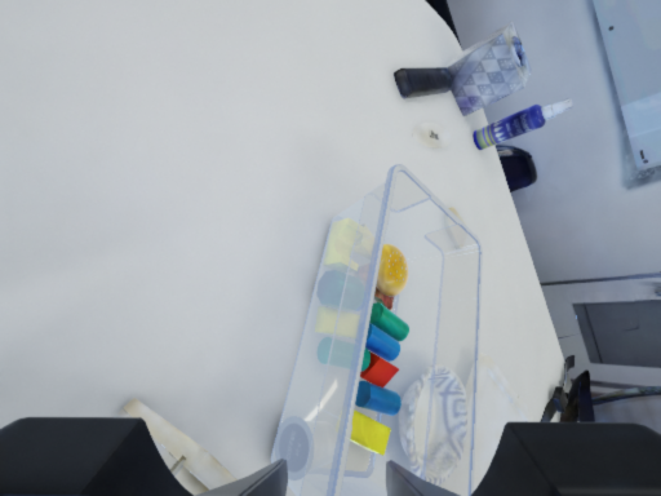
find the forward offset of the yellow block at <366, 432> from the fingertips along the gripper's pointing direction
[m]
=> 0.193 m
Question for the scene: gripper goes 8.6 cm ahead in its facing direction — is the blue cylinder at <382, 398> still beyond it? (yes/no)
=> Yes
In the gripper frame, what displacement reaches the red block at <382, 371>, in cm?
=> 5.3 cm right, 12.5 cm down and 22.6 cm forward
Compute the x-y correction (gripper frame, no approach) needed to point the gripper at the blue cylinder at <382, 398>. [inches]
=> 2.1 in right and 6.0 in down
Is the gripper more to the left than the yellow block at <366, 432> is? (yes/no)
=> Yes
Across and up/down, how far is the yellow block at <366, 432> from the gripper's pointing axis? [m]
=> 0.033 m right and 0.182 m down
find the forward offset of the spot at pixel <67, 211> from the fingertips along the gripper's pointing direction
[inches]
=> 5.1 in
